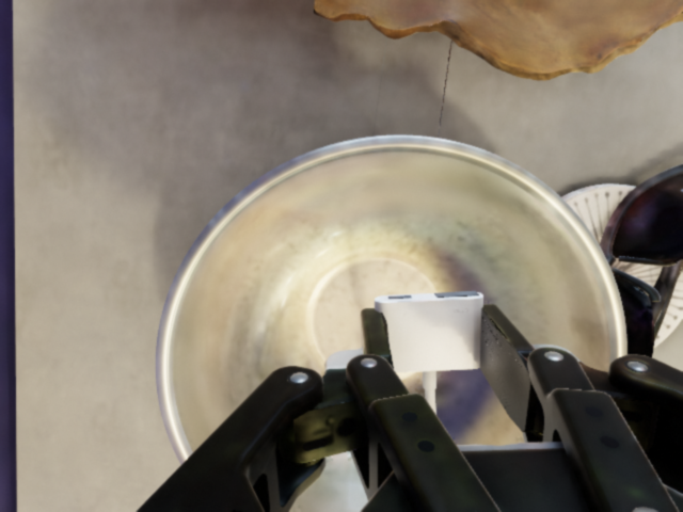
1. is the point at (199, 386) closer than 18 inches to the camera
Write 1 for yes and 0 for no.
1
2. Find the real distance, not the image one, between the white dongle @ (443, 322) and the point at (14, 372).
~10.4 inches
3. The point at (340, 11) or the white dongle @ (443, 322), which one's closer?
The white dongle @ (443, 322)
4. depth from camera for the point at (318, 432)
~4.5 inches
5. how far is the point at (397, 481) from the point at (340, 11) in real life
~7.1 inches
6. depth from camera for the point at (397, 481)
~3.3 inches
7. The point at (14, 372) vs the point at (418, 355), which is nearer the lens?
The point at (418, 355)
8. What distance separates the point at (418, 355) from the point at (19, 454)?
~10.2 inches
